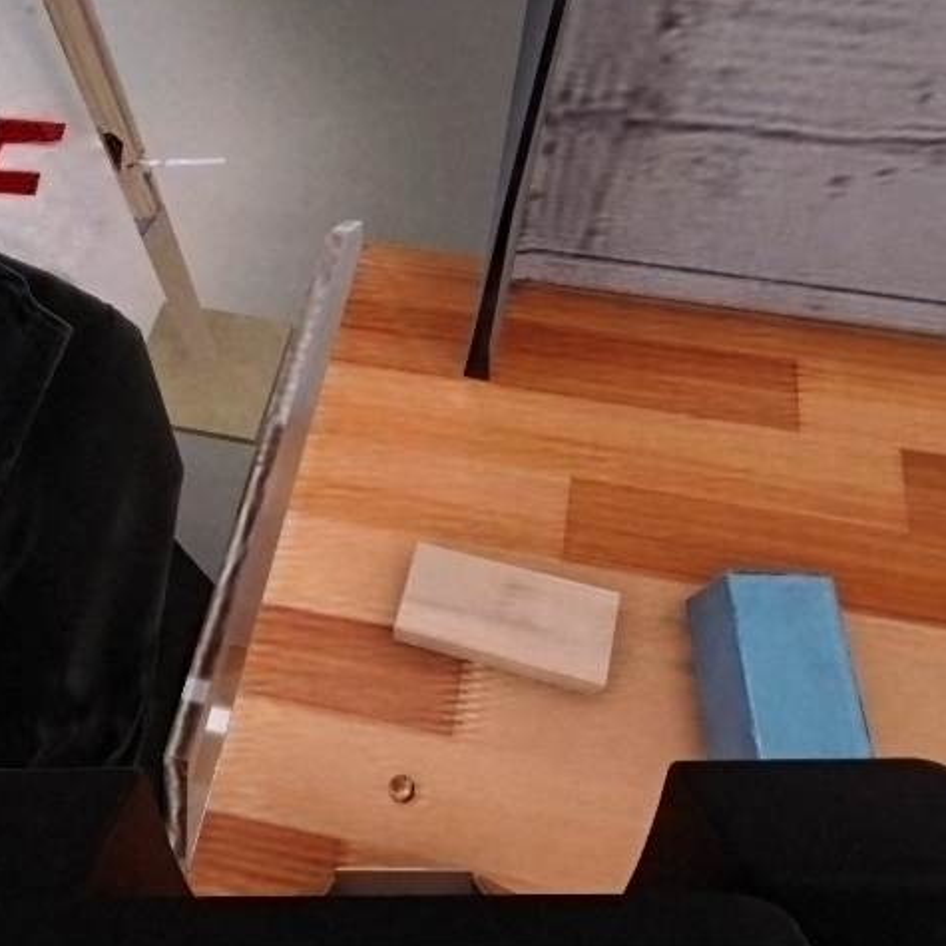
What's the remaining forward stroke to the long flat wooden block located at (530, 618)?

6.5cm

to point at the long flat wooden block located at (530, 618) how must the gripper move in left right and up down

3.8cm to the right / 3.0cm up

